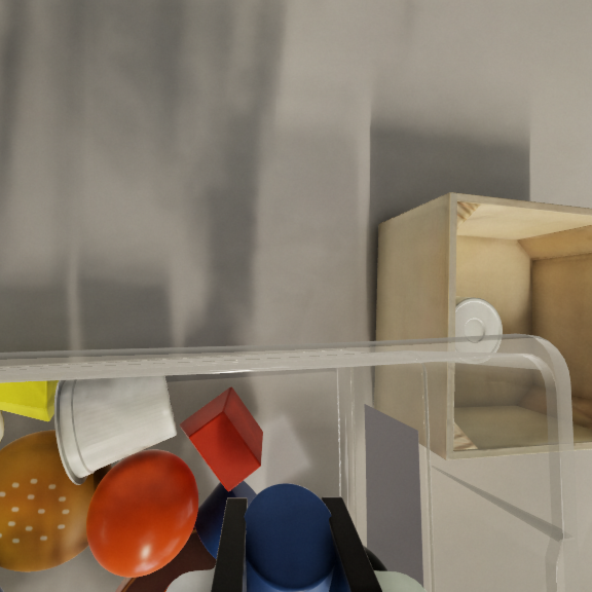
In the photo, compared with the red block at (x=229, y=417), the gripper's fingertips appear lower.
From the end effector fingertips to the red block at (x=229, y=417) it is 5.9 centimeters.
